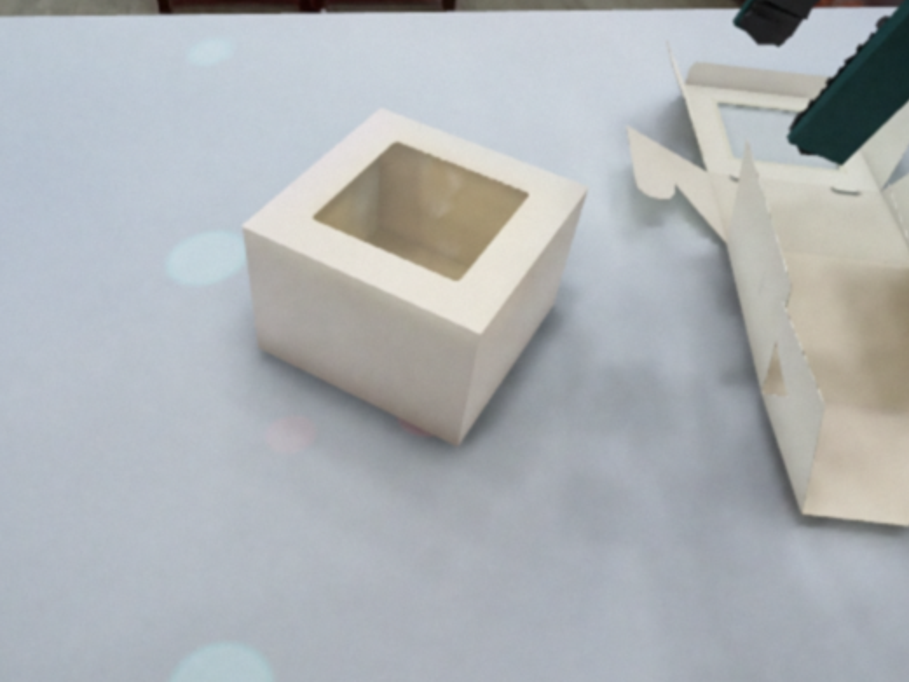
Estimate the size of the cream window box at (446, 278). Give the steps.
Physical size ≈ 14.8 cm
Edges: (277, 195), (539, 324)
Apparent size = sqrt((539 - 277)^2 + (324 - 195)^2) = 292 px
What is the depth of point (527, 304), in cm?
37.4
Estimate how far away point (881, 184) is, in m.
0.53
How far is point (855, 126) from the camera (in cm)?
26.7
